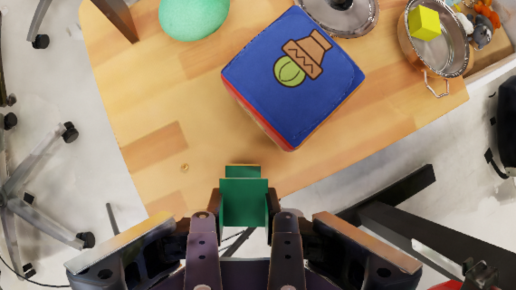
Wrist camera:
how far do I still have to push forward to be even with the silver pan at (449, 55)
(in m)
0.111

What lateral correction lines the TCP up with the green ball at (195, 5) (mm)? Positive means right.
-38

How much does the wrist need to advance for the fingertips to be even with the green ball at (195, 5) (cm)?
5.6

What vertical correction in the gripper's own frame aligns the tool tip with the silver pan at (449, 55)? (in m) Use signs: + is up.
0.128

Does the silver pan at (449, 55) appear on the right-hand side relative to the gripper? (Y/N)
Y

